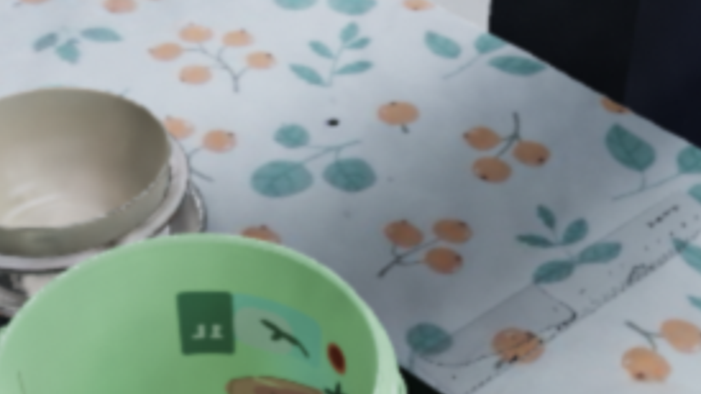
what is distance of the clear plastic ruler at (x=451, y=369) to the camera
[A] 134.4 cm
[B] 92.5 cm
[C] 63.7 cm
C
Work out how far the beige bowl at (x=67, y=190) is from the green plastic bucket at (x=93, y=392).
[A] 41.2 cm
[B] 19.5 cm
[C] 86.8 cm
[D] 183.2 cm
B
Is the beige bowl at (x=67, y=190) further back in the scene than the green plastic bucket at (x=93, y=392)?
[A] Yes
[B] No
A
Which is further off, pixel (x=318, y=72) or pixel (x=47, y=98)?
[A] pixel (x=318, y=72)
[B] pixel (x=47, y=98)
A
What's the distance from my viewpoint to pixel (x=336, y=321)?
[A] 51.8 cm
[B] 8.9 cm
[C] 16.0 cm
[D] 28.8 cm
A
Of pixel (x=182, y=349) and pixel (x=640, y=159), which has the smaller depth?
[A] pixel (x=182, y=349)
[B] pixel (x=640, y=159)
A
I'm checking: pixel (x=487, y=392) further than 130 cm from the camera?
[A] Yes
[B] No
B
How far does pixel (x=234, y=44) lie from the point of view of this shot?
[A] 167.1 cm
[B] 44.0 cm
[C] 85.8 cm
[D] 22.6 cm
C
